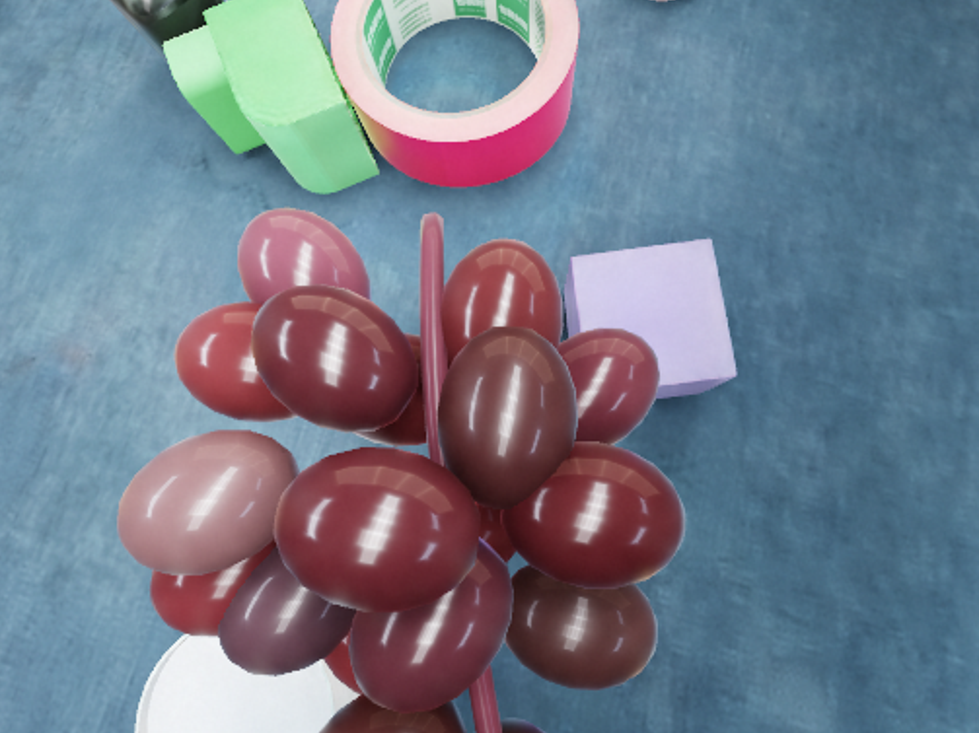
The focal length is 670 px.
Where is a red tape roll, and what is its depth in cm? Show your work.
Pixel: (547, 22)
Endpoints: (332, 56), (576, 56)
Span in pixels = 576 - 332 = 244 px
Physical span: about 9.8 cm
Depth = focal length * physical span / span in pixels = 670 * 9.8 / 244 = 26.9 cm
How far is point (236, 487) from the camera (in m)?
0.078
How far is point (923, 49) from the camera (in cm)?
30.7
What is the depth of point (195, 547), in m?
0.077
